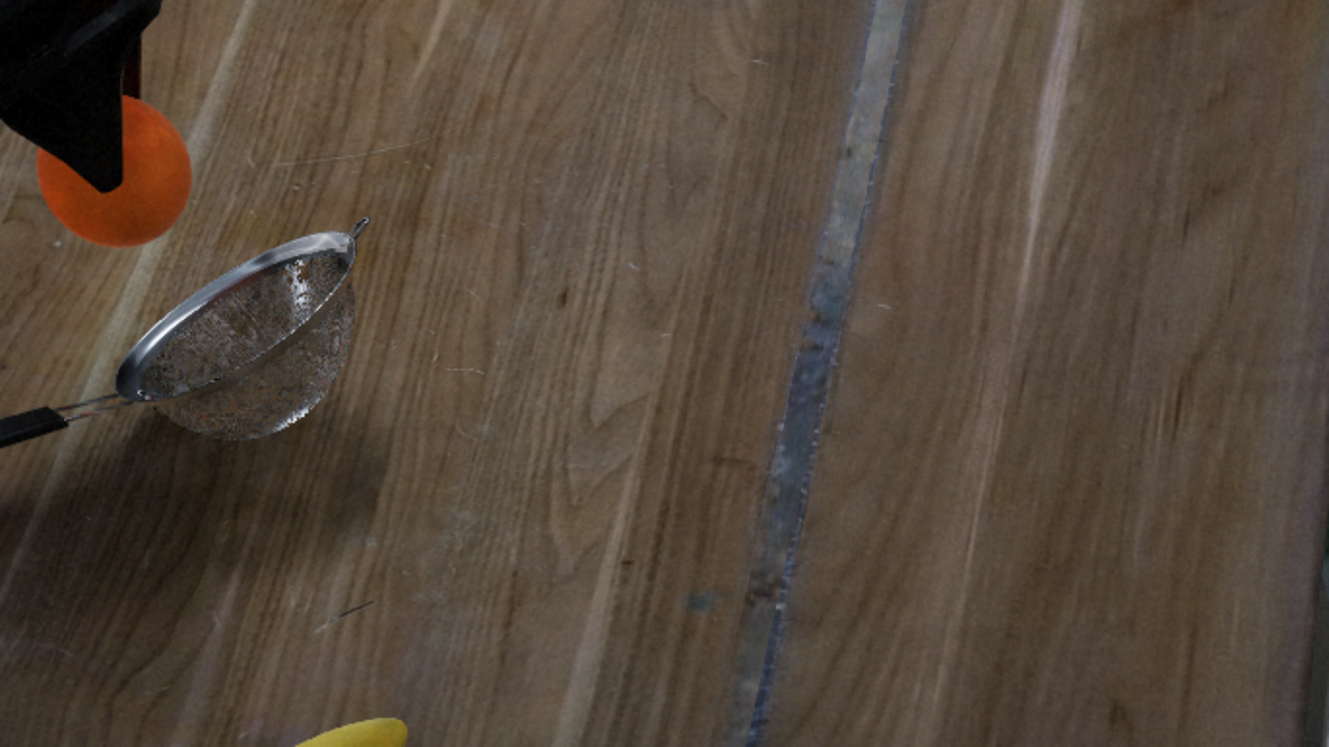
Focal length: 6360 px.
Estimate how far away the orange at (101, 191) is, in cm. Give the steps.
Real size ≈ 7.2 cm
Edges: (57, 219), (182, 140)
Size in the image = √((182 - 57)² + (219 - 140)²) = 148 px
Distance = focal length · real size / size in the image = 6360 · 7.2 / 148 = 309.4 cm
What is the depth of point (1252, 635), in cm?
306.8
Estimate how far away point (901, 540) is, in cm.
312.4
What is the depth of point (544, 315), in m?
3.282
